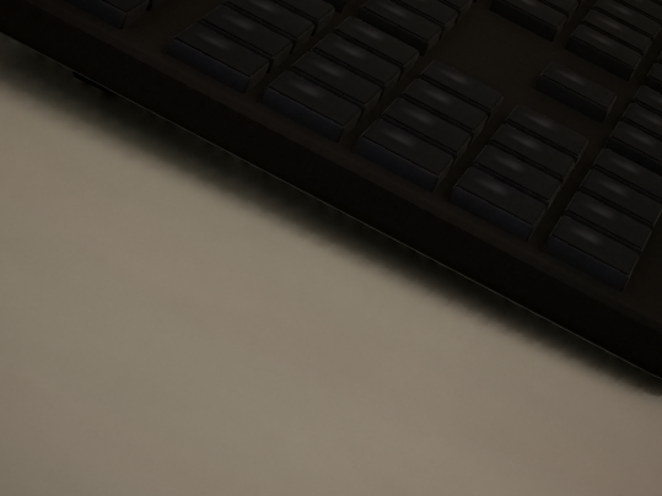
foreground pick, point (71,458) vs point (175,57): point (71,458)
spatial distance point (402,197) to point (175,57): 5 centimetres
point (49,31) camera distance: 56 centimetres
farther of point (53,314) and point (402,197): point (402,197)
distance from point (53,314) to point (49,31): 10 centimetres
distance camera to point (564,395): 54 centimetres
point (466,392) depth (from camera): 52 centimetres
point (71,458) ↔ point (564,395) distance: 13 centimetres
